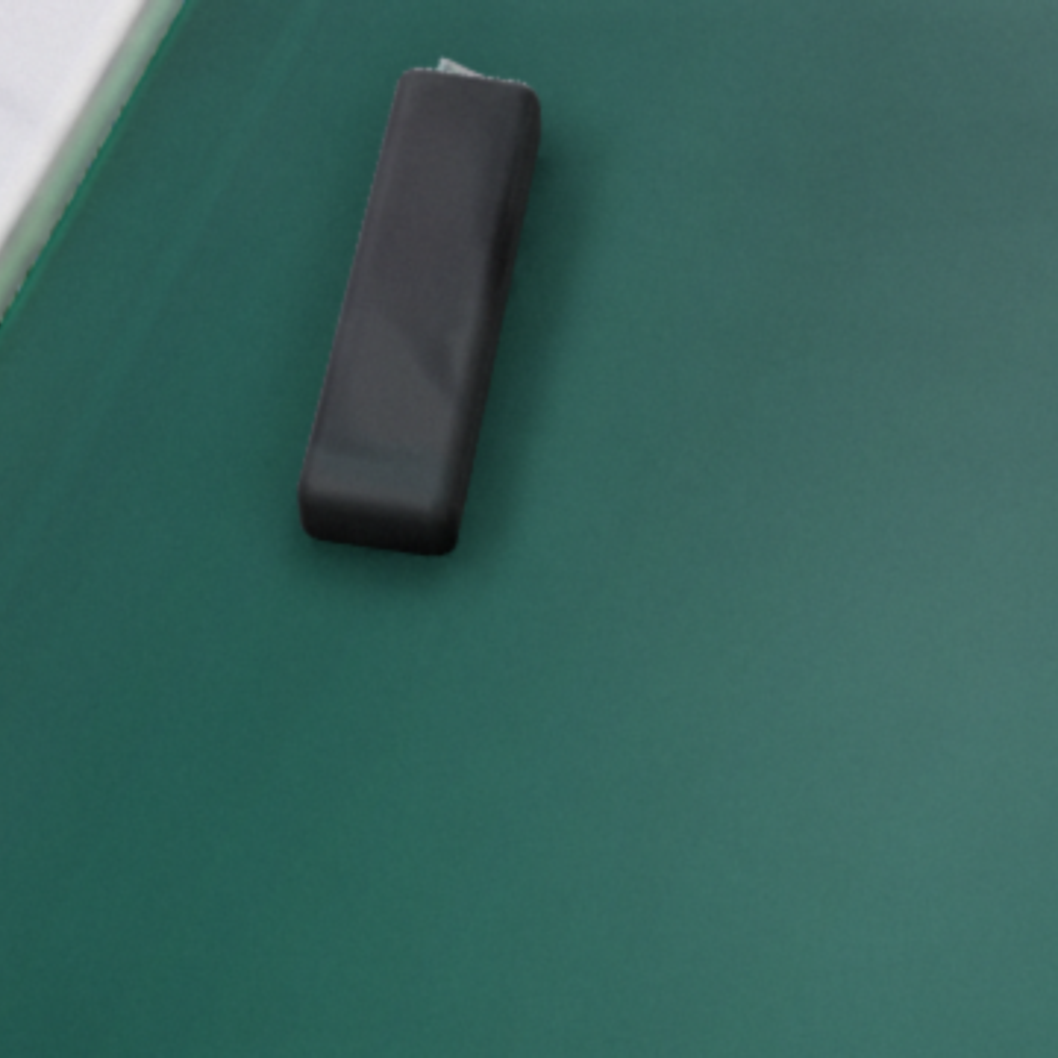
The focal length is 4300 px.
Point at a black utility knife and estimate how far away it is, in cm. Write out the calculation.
Location: (433, 265)
Edges: (343, 291), (502, 325)
Size in the image = √((502 - 343)² + (325 - 291)²) = 163 px
Actual size ≈ 2.4 cm
Depth = focal length · actual size / size in the image = 4300 · 2.4 / 163 = 63.3 cm
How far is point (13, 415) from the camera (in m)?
0.63
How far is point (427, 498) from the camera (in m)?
0.61
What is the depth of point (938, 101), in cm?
71.0
